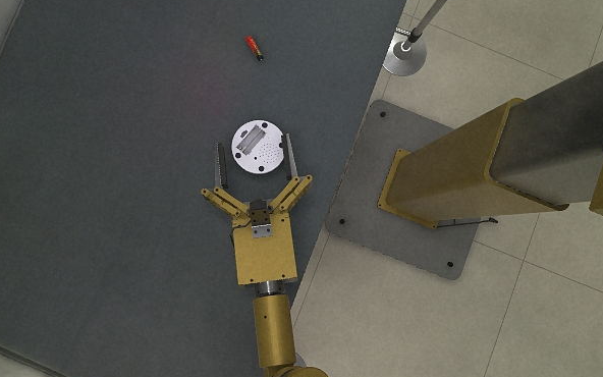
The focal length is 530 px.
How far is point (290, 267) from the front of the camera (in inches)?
28.81

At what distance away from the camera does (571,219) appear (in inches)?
66.32

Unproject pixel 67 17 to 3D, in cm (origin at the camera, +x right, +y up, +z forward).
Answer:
(-38.7, 28.2, 87.4)

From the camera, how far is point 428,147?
4.391 feet

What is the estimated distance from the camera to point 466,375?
161.4 cm

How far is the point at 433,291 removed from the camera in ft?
5.344

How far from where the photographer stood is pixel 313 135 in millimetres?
889

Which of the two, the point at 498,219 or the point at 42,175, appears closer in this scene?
the point at 42,175

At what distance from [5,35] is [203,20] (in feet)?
1.068

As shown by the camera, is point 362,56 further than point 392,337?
No

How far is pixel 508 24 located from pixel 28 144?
149.1 cm

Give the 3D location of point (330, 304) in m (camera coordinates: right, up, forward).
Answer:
(0.088, -0.350, 1.601)

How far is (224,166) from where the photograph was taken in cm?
79.0

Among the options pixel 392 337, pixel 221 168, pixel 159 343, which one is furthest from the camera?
pixel 392 337

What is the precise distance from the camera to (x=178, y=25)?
0.888 m

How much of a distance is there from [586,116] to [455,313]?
108.3cm

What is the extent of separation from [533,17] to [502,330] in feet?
3.322

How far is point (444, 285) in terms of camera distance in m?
1.633

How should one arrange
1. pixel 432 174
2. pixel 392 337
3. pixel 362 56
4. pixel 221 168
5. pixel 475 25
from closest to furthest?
pixel 221 168, pixel 362 56, pixel 432 174, pixel 392 337, pixel 475 25

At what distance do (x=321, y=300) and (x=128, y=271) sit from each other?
85.0cm

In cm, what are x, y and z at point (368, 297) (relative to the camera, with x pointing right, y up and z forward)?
(20.3, -33.0, 161.2)

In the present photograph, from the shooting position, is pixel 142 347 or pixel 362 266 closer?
pixel 142 347

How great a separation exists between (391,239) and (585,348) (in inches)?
27.63
